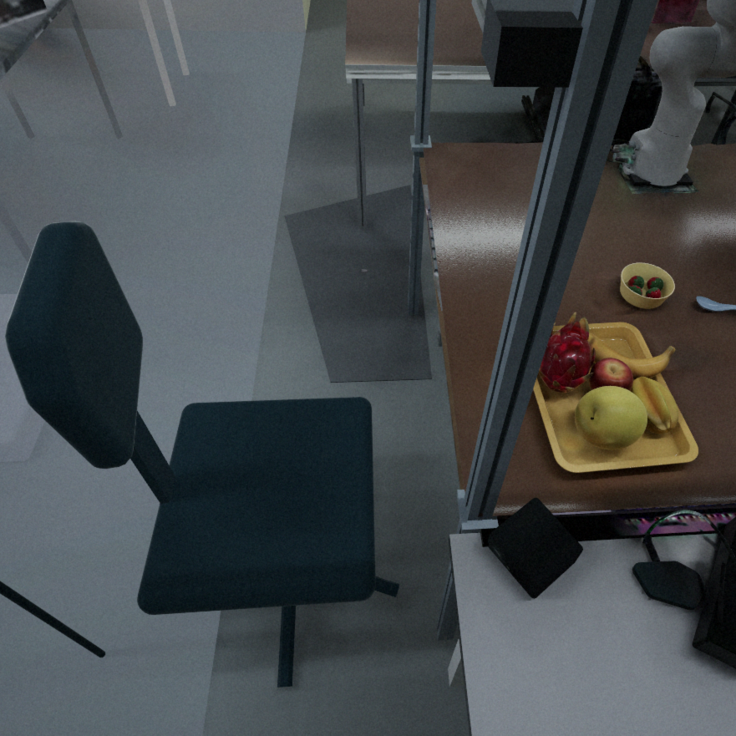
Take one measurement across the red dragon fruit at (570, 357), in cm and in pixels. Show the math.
True size ≈ 15.5 cm
Edges: (559, 392), (583, 317)
Size in pixels = √((583 − 559)² + (392 − 317)²) = 79 px
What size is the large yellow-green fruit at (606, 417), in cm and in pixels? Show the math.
True size ≈ 12.1 cm
Edges: (574, 417), (647, 417)
Size in pixels = 647 − 574 = 73 px
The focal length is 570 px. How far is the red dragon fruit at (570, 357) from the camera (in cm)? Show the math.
Distance from the camera = focal length × true size ÷ size in pixels = 570 × 15.5 ÷ 79 = 111.8 cm
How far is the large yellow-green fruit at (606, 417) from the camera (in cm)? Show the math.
Distance from the camera = focal length × true size ÷ size in pixels = 570 × 12.1 ÷ 73 = 94.5 cm
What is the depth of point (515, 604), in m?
0.86
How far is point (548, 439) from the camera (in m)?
1.04
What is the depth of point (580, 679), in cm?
80.0
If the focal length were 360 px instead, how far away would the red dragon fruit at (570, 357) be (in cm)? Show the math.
Distance from the camera = focal length × true size ÷ size in pixels = 360 × 15.5 ÷ 79 = 70.6 cm
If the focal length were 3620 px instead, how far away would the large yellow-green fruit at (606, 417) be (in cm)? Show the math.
Distance from the camera = focal length × true size ÷ size in pixels = 3620 × 12.1 ÷ 73 = 600.0 cm
